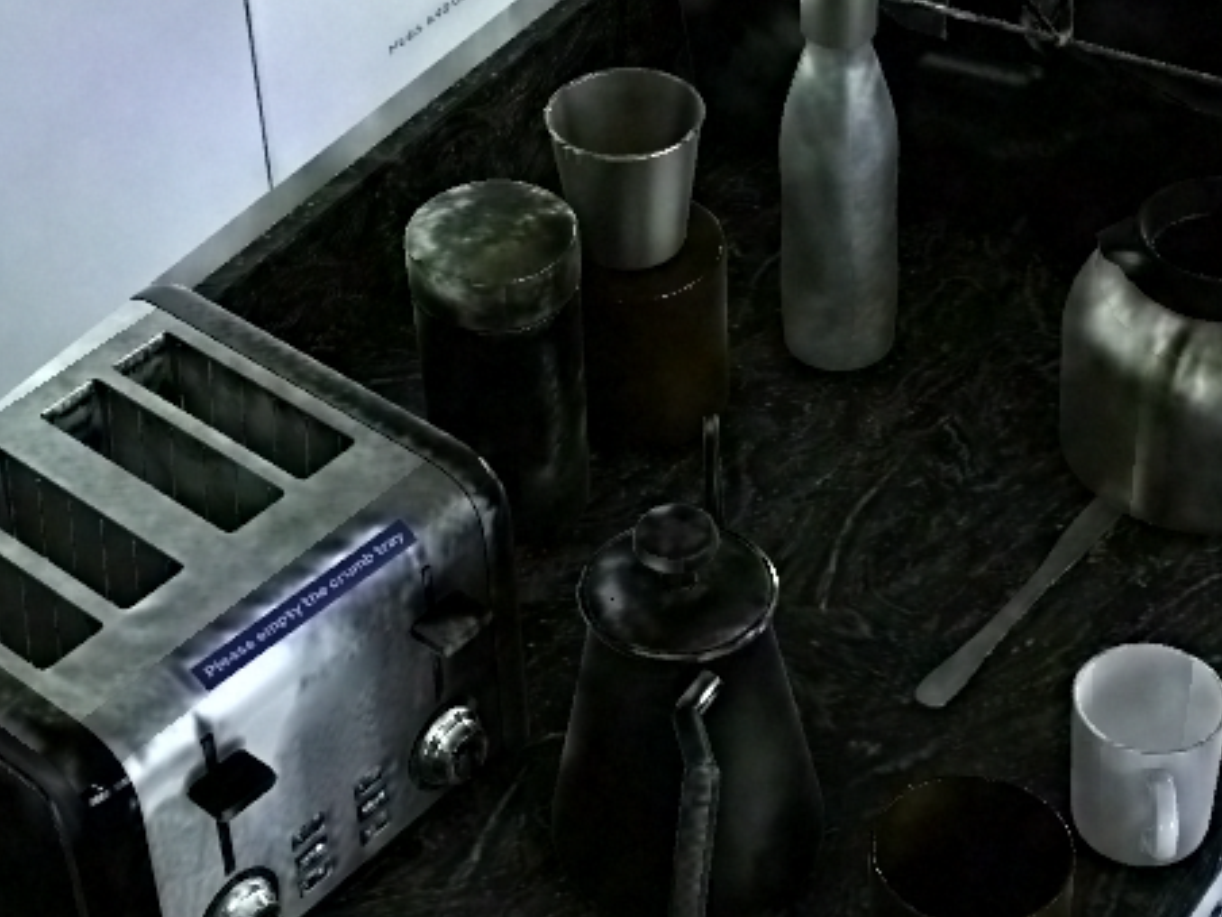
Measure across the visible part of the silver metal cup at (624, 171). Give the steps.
True span ≈ 11.3 cm
Edges: (624, 68), (624, 269)
Span in pixels = 269 - 68 = 201 px
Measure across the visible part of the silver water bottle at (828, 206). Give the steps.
True span ≈ 6.6 cm
Edges: (781, 206), (897, 206)
Span in pixels = 897 - 781 = 116 px
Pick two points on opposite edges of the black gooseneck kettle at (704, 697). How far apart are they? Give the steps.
True span ≈ 10.8 cm
Edges: (568, 726), (789, 680)
Span in pixels = √((789 - 568)² + (726 - 680)²) = 226 px
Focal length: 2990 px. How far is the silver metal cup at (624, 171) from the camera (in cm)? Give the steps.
Distance = focal length · true span / span in pixels = 2990 · 11.3 / 201 = 168.1 cm
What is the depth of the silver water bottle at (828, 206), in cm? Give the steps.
Distance = focal length · true span / span in pixels = 2990 · 6.6 / 116 = 170.1 cm
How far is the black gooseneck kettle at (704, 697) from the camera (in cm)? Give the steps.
Distance = focal length · true span / span in pixels = 2990 · 10.8 / 226 = 142.9 cm
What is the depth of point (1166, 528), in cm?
163.2
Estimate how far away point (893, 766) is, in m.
1.502
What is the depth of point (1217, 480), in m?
1.597
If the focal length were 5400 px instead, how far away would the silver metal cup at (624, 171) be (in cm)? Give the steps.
Distance = focal length · true span / span in pixels = 5400 · 11.3 / 201 = 303.6 cm
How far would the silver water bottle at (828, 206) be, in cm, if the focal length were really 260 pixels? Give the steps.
Distance = focal length · true span / span in pixels = 260 · 6.6 / 116 = 14.8 cm
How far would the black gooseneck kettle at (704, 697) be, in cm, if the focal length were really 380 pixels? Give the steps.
Distance = focal length · true span / span in pixels = 380 · 10.8 / 226 = 18.2 cm
